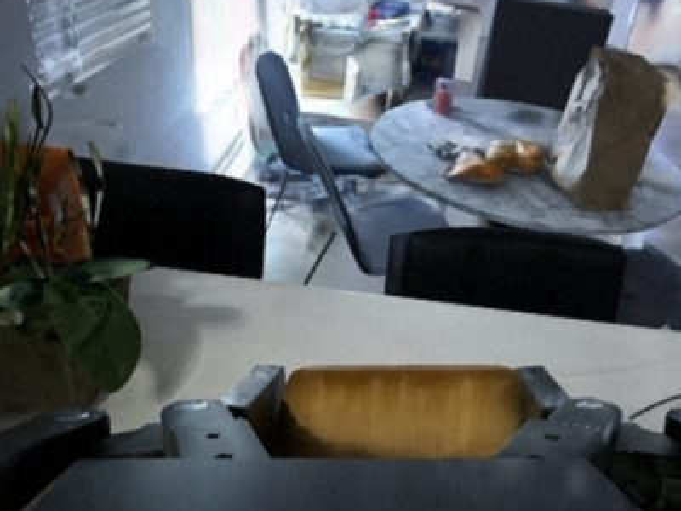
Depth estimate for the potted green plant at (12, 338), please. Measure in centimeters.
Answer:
69.3 centimeters.
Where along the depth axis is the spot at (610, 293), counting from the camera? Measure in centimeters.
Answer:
117.6 centimeters.
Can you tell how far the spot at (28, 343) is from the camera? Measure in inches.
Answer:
27.3 inches.
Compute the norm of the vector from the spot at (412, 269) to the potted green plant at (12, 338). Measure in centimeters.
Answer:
70.7 centimeters.
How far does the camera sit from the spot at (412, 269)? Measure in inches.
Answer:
47.8 inches.
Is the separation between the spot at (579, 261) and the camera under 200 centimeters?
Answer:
Yes.
